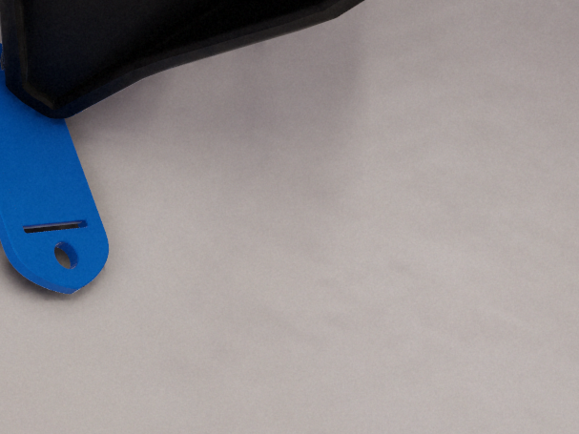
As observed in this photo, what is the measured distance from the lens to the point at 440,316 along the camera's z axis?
276 millimetres

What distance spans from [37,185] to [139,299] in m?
0.03

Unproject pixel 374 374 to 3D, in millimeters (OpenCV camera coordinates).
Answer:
(16, 29, 264)

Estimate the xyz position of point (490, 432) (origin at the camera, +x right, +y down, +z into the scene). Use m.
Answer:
(0.036, 0.039, 0.261)

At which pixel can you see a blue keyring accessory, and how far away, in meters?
(20, 143), 0.262 meters

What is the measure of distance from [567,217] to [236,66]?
0.08m

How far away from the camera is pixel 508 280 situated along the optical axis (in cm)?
28.6

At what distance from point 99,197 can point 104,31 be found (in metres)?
0.04

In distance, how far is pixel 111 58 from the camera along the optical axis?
25.7 cm

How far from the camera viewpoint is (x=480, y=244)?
291 mm

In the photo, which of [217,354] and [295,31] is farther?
[217,354]

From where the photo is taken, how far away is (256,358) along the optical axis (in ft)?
0.86

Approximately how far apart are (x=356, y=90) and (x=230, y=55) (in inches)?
1.11

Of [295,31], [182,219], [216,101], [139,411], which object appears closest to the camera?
[295,31]

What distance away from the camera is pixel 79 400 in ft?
0.81

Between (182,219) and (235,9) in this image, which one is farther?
(182,219)

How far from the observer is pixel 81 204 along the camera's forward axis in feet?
0.88

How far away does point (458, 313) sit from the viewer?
0.28 m
